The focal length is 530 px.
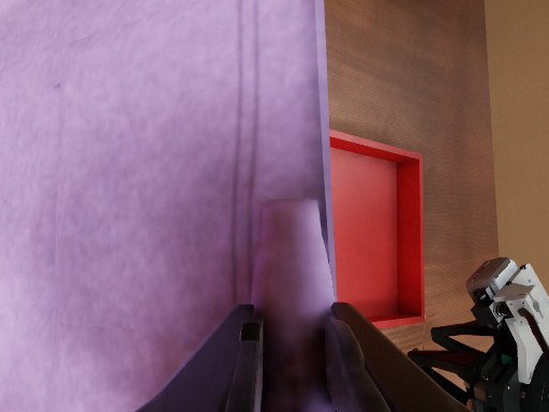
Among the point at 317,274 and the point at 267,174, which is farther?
the point at 267,174

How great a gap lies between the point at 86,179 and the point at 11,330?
0.050 metres

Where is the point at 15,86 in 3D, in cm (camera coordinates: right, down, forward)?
(-7.8, -3.6, 15.9)

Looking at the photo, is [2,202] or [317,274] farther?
[2,202]

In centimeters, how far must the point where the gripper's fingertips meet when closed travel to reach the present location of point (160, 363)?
4.4

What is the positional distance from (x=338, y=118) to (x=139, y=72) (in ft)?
1.709

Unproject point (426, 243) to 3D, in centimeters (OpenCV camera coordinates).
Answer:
(21.7, 5.3, 75.6)

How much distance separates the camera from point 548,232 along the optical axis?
863 millimetres

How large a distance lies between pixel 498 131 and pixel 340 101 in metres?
0.421

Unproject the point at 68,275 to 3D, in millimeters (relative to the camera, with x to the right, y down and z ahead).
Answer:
(-52, 18, 134)

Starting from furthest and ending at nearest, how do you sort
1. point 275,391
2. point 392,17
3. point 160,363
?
point 392,17 > point 160,363 > point 275,391

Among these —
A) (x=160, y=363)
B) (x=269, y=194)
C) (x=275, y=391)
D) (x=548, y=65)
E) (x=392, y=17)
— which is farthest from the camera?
(x=548, y=65)

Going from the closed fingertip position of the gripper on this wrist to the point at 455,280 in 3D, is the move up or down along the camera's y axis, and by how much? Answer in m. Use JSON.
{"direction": "down", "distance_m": 0.094}

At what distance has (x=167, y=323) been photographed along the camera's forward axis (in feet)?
0.374

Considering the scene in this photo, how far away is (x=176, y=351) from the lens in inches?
4.33

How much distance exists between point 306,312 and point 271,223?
17mm

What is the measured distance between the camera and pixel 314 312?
0.071m

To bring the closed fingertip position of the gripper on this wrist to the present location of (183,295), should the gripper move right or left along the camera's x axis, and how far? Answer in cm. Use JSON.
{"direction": "left", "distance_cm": 2.2}

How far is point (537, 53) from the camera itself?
87.6cm

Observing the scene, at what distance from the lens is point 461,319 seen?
81.4cm

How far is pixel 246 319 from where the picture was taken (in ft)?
0.220

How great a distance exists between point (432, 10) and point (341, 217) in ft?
1.318

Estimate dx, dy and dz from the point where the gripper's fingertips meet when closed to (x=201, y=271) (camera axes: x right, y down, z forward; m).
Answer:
(-0.017, -0.007, 0.027)

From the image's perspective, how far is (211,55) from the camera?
119 mm

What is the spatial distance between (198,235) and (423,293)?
0.604m

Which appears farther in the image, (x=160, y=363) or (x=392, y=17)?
(x=392, y=17)

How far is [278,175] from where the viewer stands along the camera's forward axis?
0.096 meters
